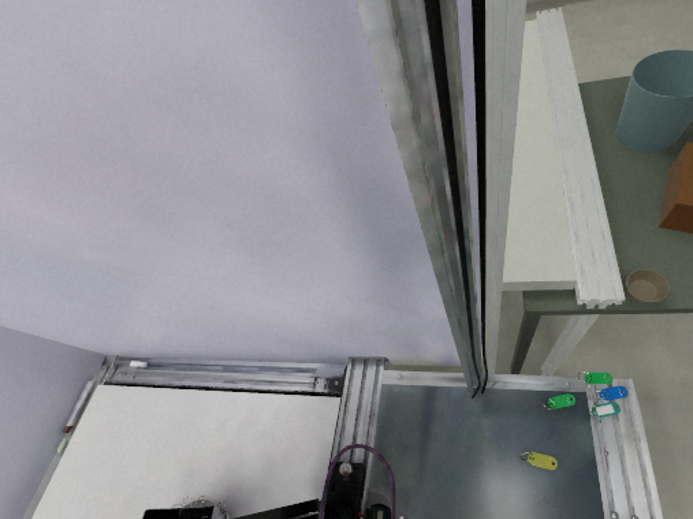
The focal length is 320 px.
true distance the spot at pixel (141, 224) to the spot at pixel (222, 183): 14 centimeters
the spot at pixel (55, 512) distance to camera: 84 centimeters
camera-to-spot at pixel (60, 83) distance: 27 centimeters
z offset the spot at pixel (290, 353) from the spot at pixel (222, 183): 47 centimeters
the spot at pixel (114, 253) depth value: 48 centimeters
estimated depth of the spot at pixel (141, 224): 40 centimeters
